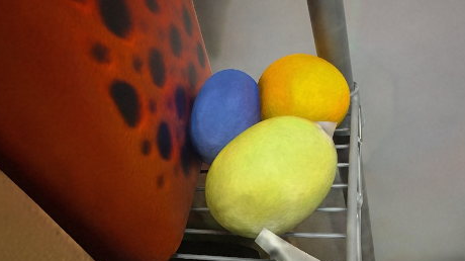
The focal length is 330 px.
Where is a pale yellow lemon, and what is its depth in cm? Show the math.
Pixel: (263, 187)
Edges: (209, 211), (317, 209)
Span in pixels = √((317 - 209)² + (211 - 209)²) = 108 px
Actual span ≈ 6.1 cm
Distance from the camera = focal length × actual span / span in pixels = 330 × 6.1 / 108 = 18.6 cm
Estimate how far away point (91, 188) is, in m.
0.151
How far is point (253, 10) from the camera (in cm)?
33.1
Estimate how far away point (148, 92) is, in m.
0.181
